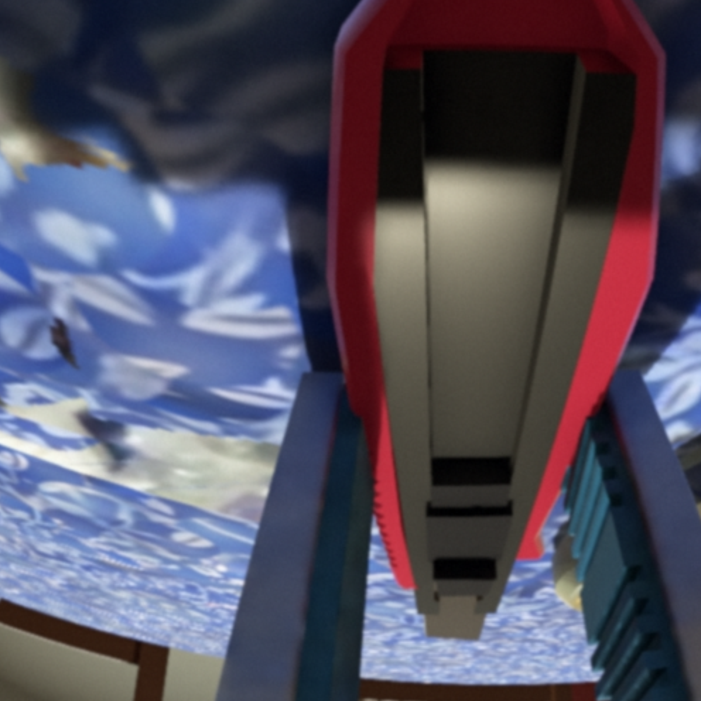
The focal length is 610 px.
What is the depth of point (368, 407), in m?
0.073
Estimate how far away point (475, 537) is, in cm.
9.9
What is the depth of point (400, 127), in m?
0.047
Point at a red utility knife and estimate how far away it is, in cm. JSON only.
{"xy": [474, 180], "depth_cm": 5.5}
